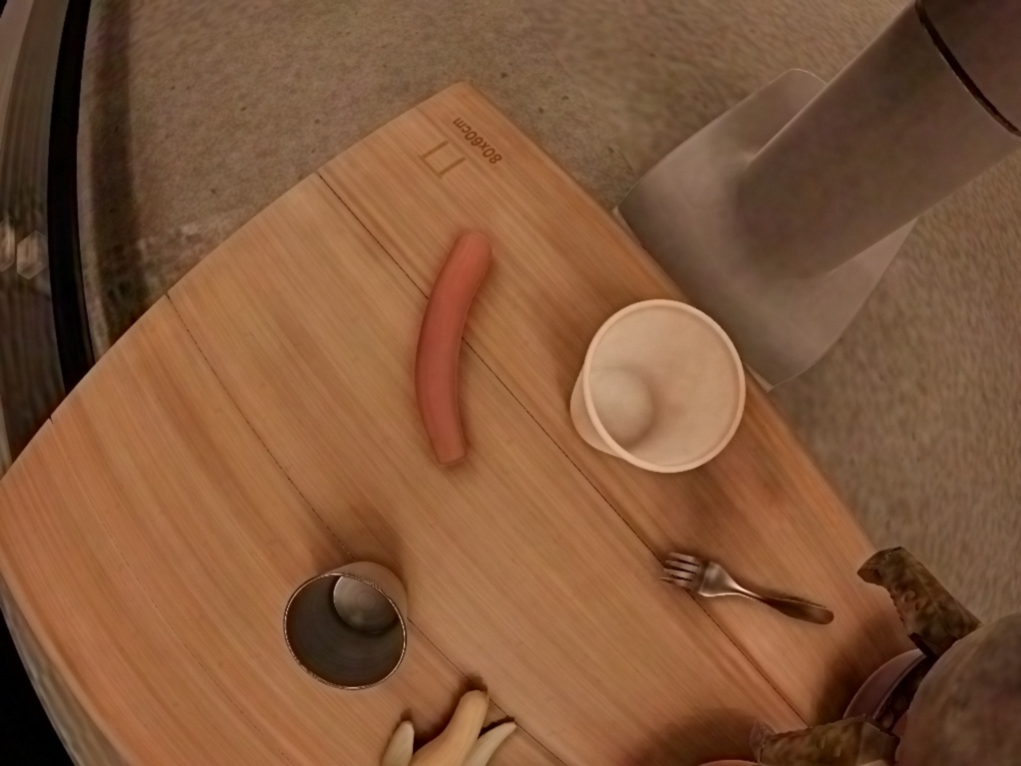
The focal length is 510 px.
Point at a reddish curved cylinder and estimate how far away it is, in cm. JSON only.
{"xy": [455, 276], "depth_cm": 31.5}
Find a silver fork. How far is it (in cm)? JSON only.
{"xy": [723, 582], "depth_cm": 31.9}
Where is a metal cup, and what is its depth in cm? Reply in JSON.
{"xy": [345, 621], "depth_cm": 29.4}
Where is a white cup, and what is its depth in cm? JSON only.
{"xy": [663, 409], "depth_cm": 32.7}
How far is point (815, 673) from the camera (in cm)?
31.9
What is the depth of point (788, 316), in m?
0.60
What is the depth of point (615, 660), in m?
0.31
